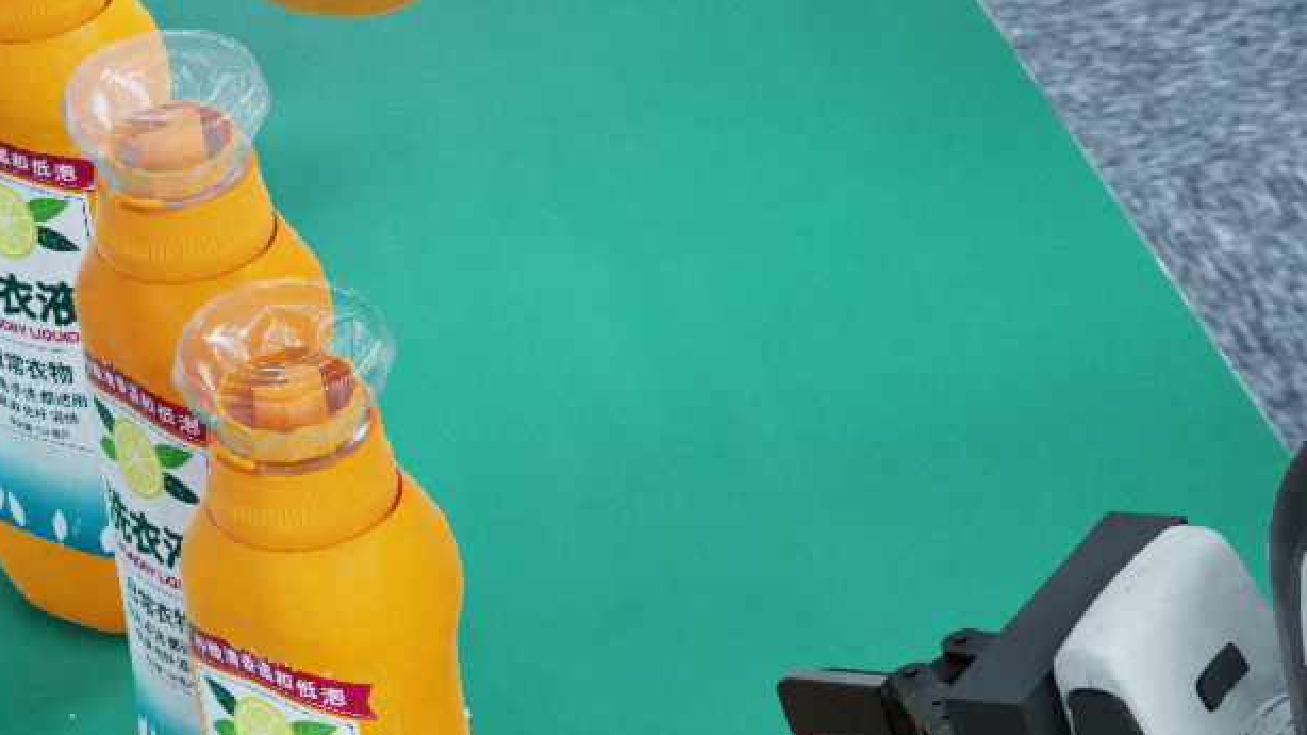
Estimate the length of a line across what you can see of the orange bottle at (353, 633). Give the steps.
Actual size: about 8.3 cm
Opposite edges: (189, 649), (457, 623)
Size in pixels = sqrt((457 - 189)^2 + (649 - 623)^2) = 269 px
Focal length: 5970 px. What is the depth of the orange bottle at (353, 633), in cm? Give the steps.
Distance from the camera = focal length * actual size / size in pixels = 5970 * 8.3 / 269 = 184.2 cm
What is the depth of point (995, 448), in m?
2.14
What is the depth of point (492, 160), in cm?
232.6
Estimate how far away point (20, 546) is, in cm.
210.1
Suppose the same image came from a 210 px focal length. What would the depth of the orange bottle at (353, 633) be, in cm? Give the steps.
Distance from the camera = focal length * actual size / size in pixels = 210 * 8.3 / 269 = 6.5 cm
